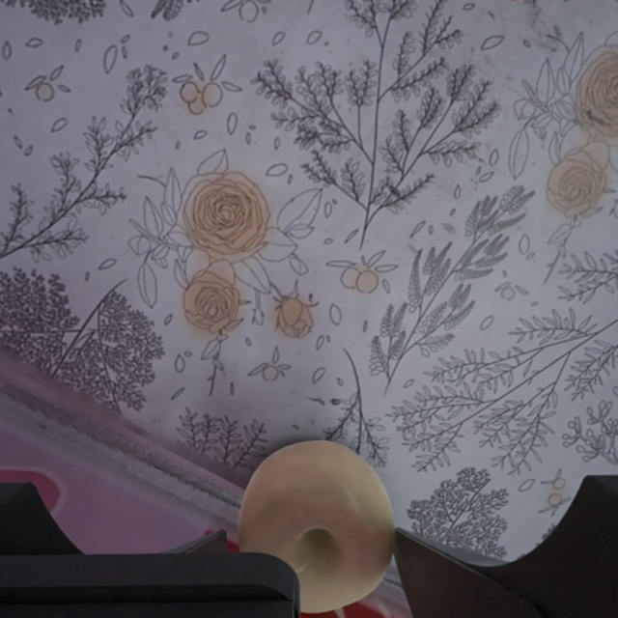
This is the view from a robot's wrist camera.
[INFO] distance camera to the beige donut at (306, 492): 113 mm.
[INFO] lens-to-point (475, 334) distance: 140 mm.
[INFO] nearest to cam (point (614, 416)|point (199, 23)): Point (199, 23).
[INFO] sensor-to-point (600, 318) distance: 139 mm.
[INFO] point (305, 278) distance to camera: 136 mm.
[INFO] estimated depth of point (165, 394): 142 mm.
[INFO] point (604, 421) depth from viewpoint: 146 mm.
